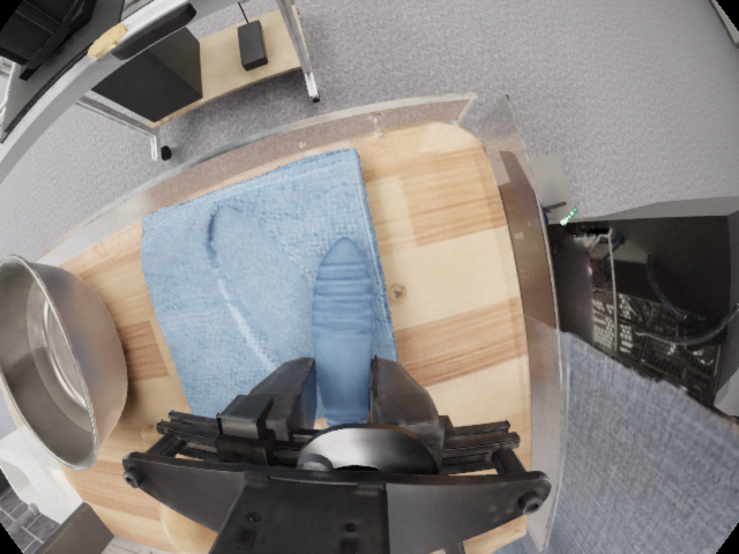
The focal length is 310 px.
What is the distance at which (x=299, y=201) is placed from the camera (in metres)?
0.111

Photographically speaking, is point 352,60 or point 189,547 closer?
point 189,547

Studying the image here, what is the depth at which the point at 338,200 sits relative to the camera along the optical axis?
0.111 m

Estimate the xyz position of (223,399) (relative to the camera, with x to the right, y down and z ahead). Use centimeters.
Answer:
(-6.6, 5.6, 12.0)

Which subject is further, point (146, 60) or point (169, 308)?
point (146, 60)

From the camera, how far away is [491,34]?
0.650 m

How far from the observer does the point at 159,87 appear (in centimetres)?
46.3

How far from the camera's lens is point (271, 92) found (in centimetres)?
67.1

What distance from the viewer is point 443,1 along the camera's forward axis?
636 mm

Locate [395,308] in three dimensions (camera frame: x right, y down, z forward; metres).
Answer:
(0.011, 0.013, 0.125)

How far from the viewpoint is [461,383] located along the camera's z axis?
5.08 inches

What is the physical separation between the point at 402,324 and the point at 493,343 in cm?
4.3

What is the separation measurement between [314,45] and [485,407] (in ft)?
2.926

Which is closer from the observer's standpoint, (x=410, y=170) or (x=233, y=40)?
(x=410, y=170)

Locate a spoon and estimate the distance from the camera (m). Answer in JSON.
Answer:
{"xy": [343, 269], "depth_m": 0.103}

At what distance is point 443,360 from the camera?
0.419 ft

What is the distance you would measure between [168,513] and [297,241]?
167 mm

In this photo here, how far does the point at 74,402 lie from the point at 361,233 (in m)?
0.222

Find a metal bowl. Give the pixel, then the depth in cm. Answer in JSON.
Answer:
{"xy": [79, 407], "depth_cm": 12.5}
